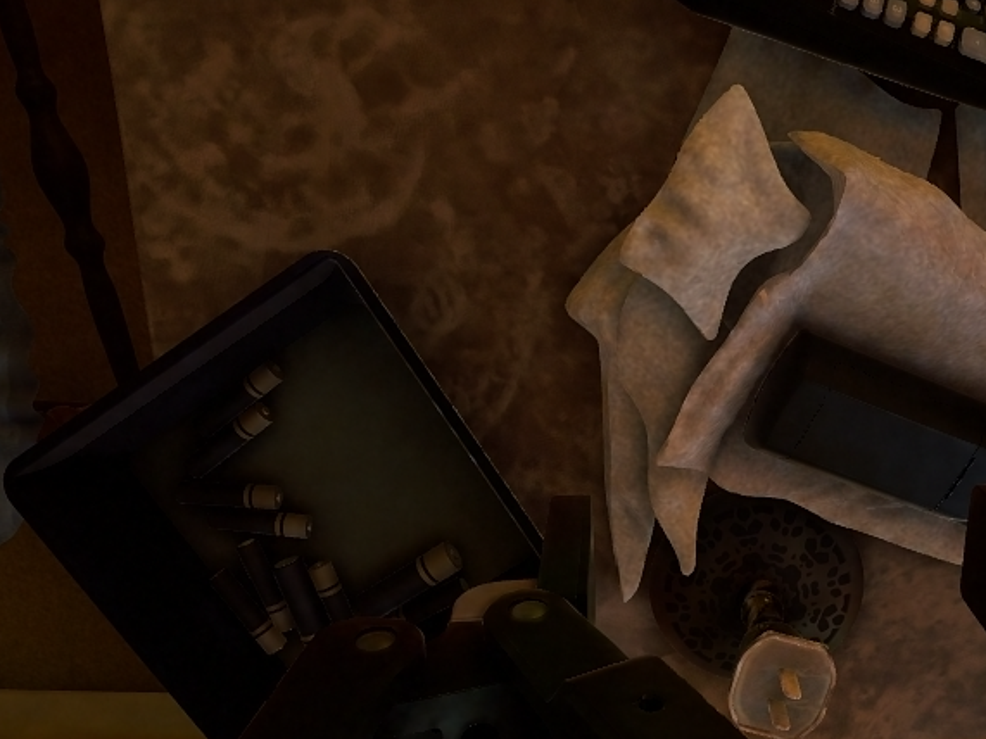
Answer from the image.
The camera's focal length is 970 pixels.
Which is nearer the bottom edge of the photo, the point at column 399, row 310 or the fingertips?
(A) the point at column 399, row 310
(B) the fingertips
B
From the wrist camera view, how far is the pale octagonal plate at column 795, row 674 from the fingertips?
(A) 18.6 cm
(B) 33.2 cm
A
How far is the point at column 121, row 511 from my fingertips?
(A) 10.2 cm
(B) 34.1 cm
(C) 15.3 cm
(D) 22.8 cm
B
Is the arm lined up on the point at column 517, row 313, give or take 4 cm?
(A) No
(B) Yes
A
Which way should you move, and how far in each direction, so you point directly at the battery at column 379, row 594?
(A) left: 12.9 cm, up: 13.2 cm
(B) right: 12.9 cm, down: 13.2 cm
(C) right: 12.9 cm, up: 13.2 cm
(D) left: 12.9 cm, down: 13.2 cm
D
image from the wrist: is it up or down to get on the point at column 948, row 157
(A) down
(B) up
B
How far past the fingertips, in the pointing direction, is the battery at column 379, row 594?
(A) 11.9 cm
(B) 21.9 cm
B
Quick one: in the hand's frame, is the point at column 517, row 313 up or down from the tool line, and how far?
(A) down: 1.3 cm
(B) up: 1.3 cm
A
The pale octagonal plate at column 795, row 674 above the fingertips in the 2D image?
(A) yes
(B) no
B
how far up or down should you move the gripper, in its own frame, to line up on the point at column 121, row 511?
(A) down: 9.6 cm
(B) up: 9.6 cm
A
